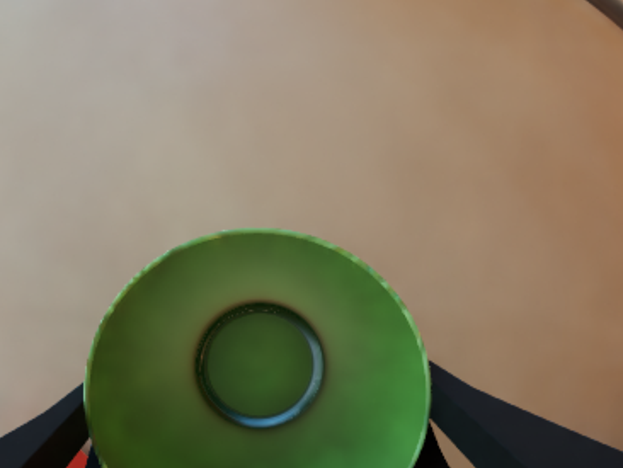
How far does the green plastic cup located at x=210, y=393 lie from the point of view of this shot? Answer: Approximately 14.9 cm.
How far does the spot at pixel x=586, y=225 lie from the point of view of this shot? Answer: Approximately 24.5 cm.
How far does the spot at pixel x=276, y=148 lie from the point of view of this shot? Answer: Approximately 22.3 cm.
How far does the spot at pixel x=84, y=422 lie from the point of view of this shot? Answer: Approximately 6.9 cm.
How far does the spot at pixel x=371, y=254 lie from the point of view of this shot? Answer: Approximately 22.0 cm.
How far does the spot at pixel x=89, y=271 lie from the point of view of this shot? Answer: Approximately 19.8 cm.
